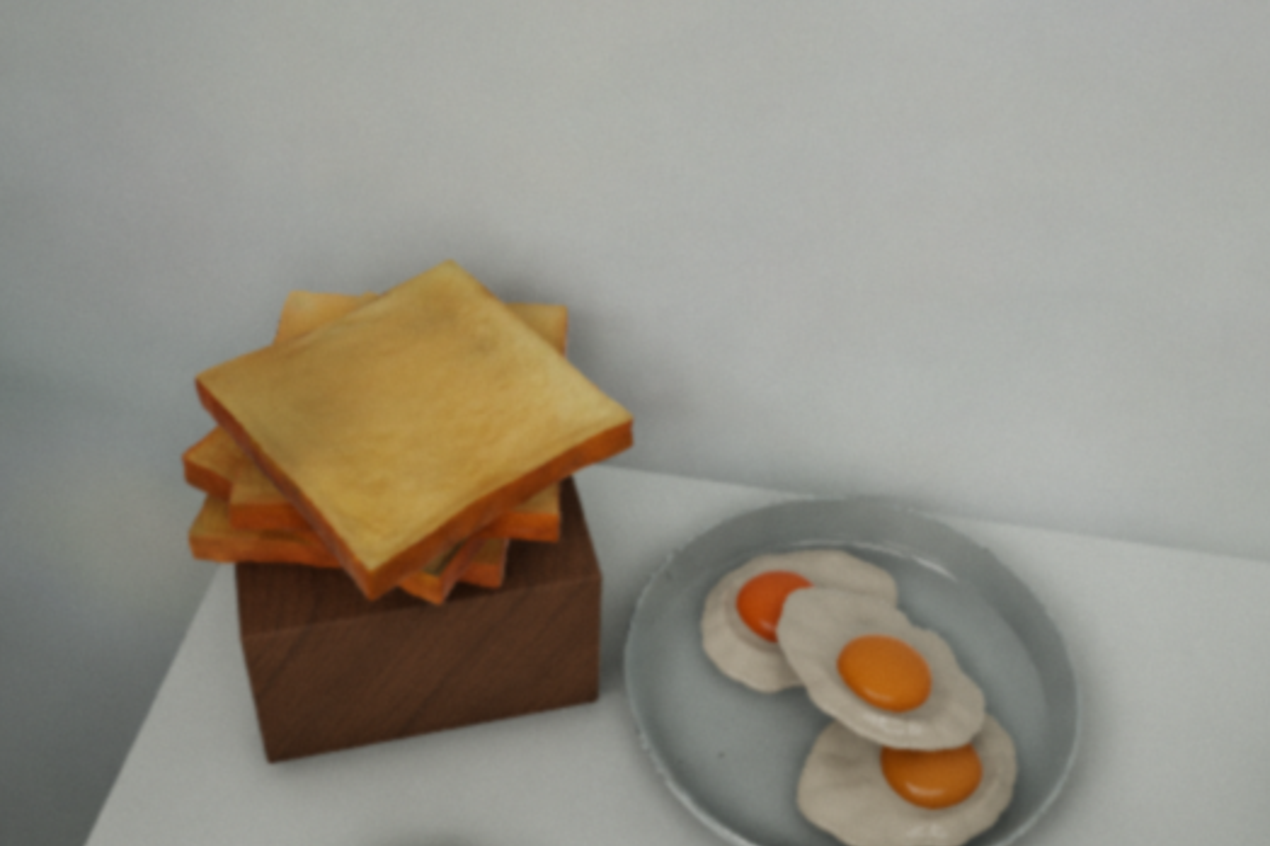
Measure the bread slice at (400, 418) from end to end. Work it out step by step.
Physical span ≈ 11.5 cm
Endpoints: (278, 491), (540, 335)
Span in the image = √((540 - 278)² + (491 - 335)²) = 305 px
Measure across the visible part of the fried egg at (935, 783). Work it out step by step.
Physical span ≈ 8.5 cm
Endpoints: (797, 790), (1015, 779)
Span in the image = √((1015 - 797)² + (790 - 779)²) = 218 px
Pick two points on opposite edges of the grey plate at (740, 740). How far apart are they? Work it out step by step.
Physical span ≈ 18.2 cm
Endpoints: (630, 617), (1073, 765)
Span in the image = √((1073 - 630)² + (765 - 617)²) = 467 px
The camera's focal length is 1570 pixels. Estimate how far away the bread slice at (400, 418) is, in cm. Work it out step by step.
Distance from the camera = focal length · physical span / span in the image = 1570 · 11.5 / 305 = 59.2 cm
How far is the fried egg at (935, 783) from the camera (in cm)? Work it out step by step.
Distance from the camera = focal length · physical span / span in the image = 1570 · 8.5 / 218 = 61.2 cm
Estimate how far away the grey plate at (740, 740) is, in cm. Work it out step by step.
Distance from the camera = focal length · physical span / span in the image = 1570 · 18.2 / 467 = 61.2 cm
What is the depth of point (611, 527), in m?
0.706
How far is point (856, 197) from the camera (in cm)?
61.3
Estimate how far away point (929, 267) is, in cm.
63.0
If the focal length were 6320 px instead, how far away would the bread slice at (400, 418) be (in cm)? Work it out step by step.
Distance from the camera = focal length · physical span / span in the image = 6320 · 11.5 / 305 = 238.3 cm
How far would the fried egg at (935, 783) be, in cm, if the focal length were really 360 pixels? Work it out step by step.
Distance from the camera = focal length · physical span / span in the image = 360 · 8.5 / 218 = 14.0 cm
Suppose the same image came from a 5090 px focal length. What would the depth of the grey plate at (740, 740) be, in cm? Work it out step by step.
Distance from the camera = focal length · physical span / span in the image = 5090 · 18.2 / 467 = 198.4 cm
